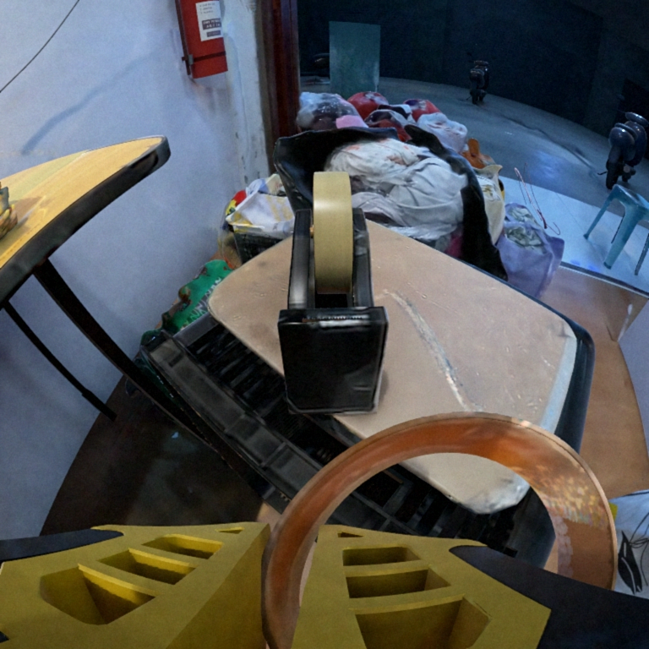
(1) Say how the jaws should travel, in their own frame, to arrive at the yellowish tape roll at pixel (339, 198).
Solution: Right 16mm, then up 130mm, then forward 120mm
